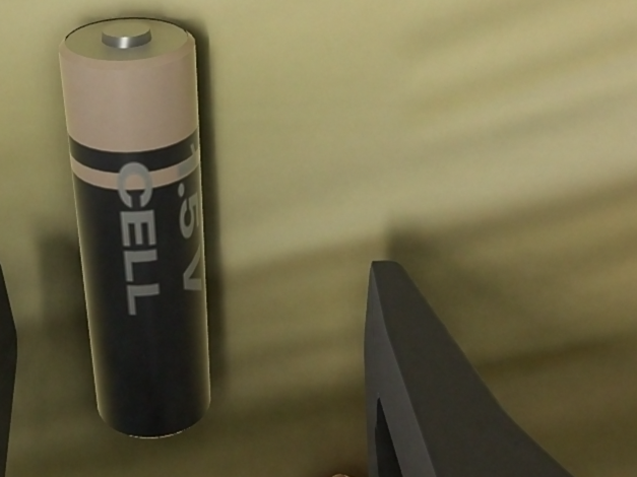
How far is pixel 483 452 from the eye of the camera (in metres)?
0.085

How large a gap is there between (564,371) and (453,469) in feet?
0.240

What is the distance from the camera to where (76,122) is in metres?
0.117

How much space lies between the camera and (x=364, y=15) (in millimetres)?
125

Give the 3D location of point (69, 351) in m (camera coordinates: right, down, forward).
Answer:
(-0.033, 0.015, 0.146)

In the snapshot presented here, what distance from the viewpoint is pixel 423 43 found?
0.127 m

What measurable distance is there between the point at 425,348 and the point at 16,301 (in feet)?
0.209

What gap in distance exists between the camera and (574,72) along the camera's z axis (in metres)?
0.130

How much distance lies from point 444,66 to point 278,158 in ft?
0.073

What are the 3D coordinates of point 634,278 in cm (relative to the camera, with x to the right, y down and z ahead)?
(4.0, 0.5, 14.5)

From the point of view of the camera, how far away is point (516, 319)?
0.483ft

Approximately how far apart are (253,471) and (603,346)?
0.051 m

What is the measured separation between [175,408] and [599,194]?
5.8cm

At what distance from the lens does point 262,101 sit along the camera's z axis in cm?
13.0

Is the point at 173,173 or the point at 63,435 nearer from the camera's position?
the point at 173,173

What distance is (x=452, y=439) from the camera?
0.086 m

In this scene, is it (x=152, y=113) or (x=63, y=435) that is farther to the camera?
(x=63, y=435)

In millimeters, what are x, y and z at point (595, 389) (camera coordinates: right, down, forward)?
(38, 21, 154)

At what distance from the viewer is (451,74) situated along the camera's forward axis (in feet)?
0.424

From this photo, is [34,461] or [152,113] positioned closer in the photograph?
[152,113]

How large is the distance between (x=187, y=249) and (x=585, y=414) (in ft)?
0.211
